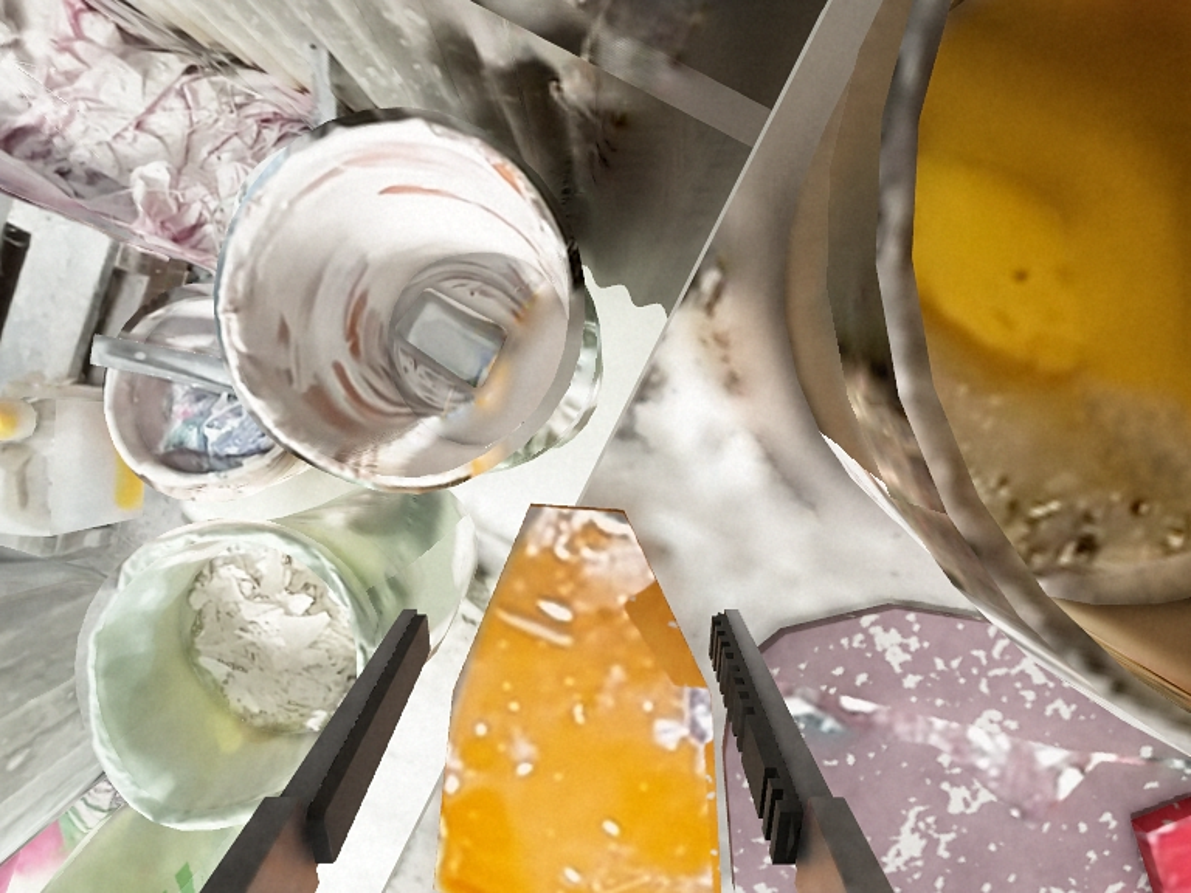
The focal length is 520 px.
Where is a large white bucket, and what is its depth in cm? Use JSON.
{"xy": [309, 369], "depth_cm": 45.1}
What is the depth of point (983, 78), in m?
0.126
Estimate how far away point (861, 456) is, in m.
0.106
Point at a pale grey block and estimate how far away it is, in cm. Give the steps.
Location: (442, 318)
Opposite edges: (411, 305), (494, 361)
Span in the image = √((494 − 411)² + (361 − 305)²) = 100 px
Actual span ≈ 11.0 cm
Depth = focal length × actual span / span in the image = 520 × 11.0 / 100 = 57.2 cm
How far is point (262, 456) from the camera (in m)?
0.670
